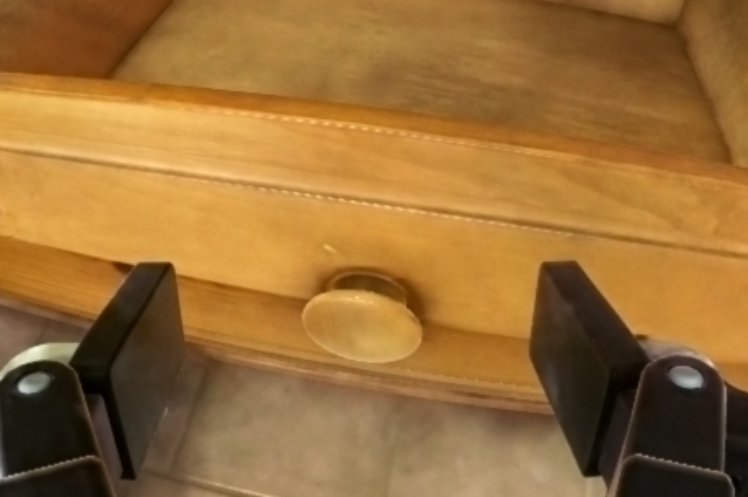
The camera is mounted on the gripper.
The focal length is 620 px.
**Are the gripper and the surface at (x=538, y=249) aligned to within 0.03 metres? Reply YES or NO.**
NO

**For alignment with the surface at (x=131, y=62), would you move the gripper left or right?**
left

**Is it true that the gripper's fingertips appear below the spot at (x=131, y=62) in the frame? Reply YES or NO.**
YES

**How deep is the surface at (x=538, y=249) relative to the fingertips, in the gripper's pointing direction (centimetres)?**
7.4

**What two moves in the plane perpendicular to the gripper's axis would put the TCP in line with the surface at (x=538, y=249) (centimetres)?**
right by 6.1, down by 2.4

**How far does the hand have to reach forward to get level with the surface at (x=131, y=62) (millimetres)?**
359

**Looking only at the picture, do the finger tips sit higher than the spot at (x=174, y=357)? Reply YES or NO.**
YES

